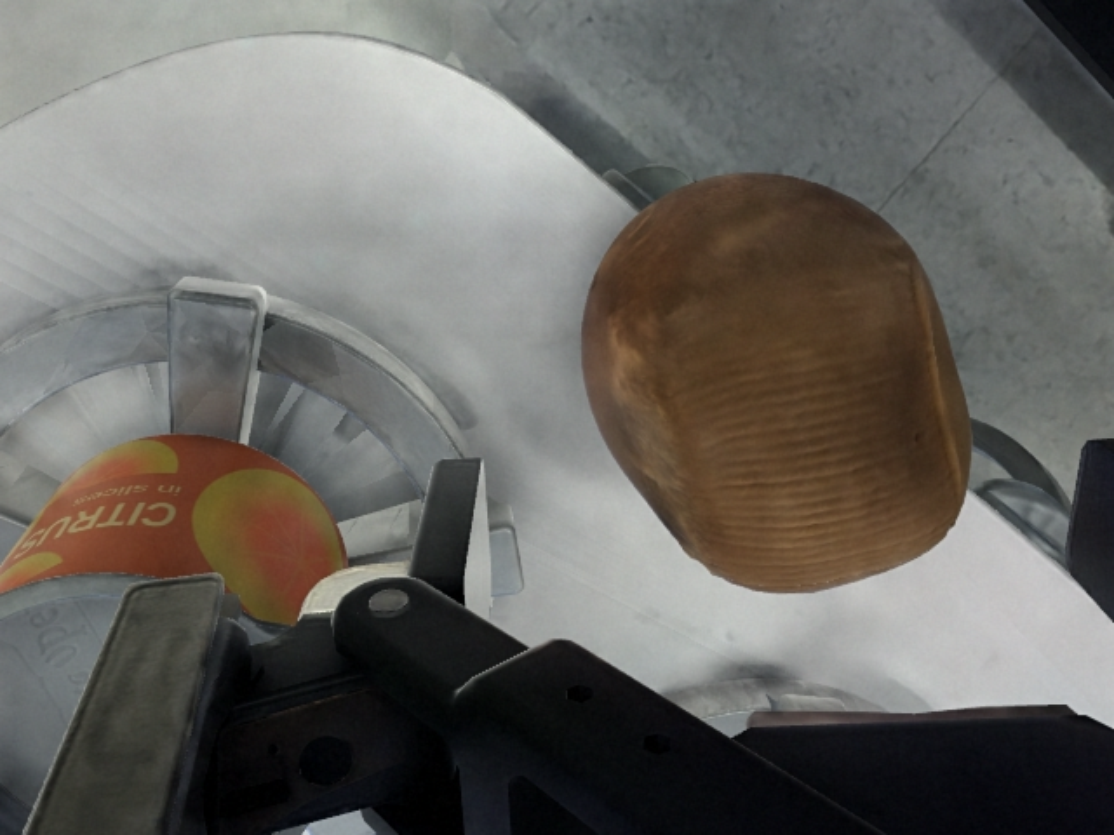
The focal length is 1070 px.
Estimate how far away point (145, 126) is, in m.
0.22
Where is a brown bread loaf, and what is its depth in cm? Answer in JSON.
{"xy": [728, 348], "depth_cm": 17.7}
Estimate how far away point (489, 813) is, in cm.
9.6
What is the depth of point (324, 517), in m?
0.22
